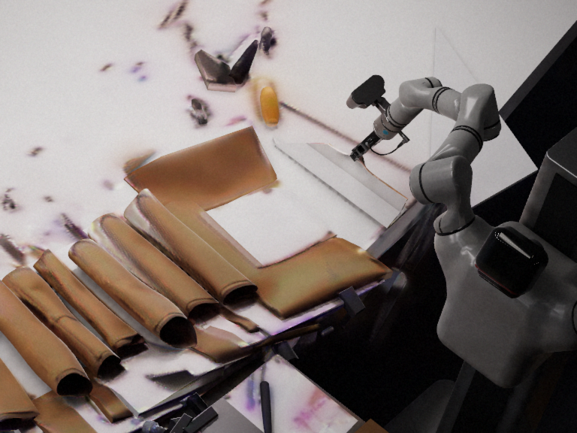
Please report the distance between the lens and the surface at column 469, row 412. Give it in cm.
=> About 431 centimeters.
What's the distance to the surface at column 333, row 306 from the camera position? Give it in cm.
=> About 429 centimeters.
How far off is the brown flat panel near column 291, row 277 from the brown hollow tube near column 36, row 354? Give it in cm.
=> About 63 centimeters apart.
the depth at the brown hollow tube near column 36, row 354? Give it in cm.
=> Depth: 395 centimeters.
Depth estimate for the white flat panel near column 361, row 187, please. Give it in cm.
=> I'd say 451 centimeters.
